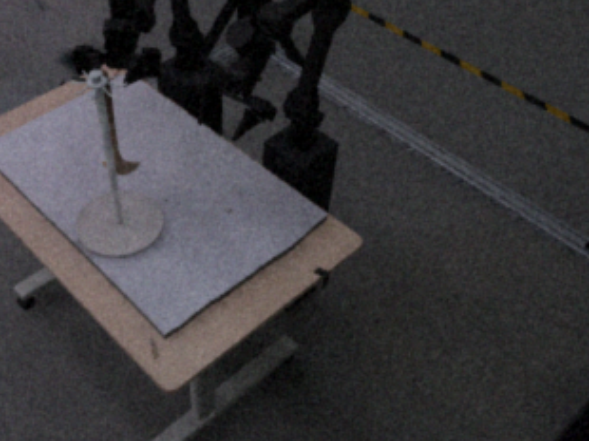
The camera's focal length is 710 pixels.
Where along the depth axis is the spot at pixel (287, 130), counting from the camera?
1) 46.6 feet 2) 12.3 feet 3) 6.3 feet 4) 23.9 feet
Answer: 3) 6.3 feet
Depth of the spot at pixel (276, 354) from the viewer?
1) 10.1 feet 2) 6.8 feet
Answer: 2) 6.8 feet
What's the range from the camera to the spot at pixel (168, 76)?
1) 6.8 feet 2) 4.1 feet 3) 2.5 feet
Answer: 1) 6.8 feet
Say how far the white utensil stand at (128, 215) is from the spot at pixel (249, 384).
1) 3.8 feet 2) 2.1 feet
Answer: 2) 2.1 feet
What's the length of the vector from the spot at pixel (287, 130) to the spot at pixel (86, 158)?
1) 3.7 feet 2) 1.8 feet
Answer: 2) 1.8 feet
Report the depth value at the white utensil stand at (128, 215).
1) 3.9 feet 2) 2.7 feet 3) 5.4 feet
Answer: 3) 5.4 feet
How far apart, point to point, are the spot at pixel (168, 76) and the spot at pixel (284, 227)?
1) 2.2 feet 2) 1.3 feet
Answer: 1) 2.2 feet
